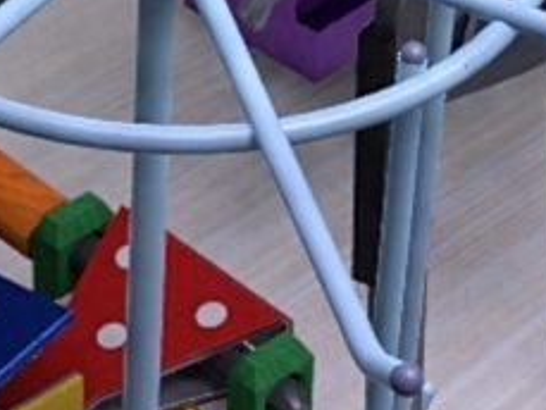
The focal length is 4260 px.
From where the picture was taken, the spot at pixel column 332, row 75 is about 116.1 centimeters away.
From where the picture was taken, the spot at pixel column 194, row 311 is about 99.4 centimeters away.
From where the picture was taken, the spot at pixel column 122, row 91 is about 115.3 centimeters away.
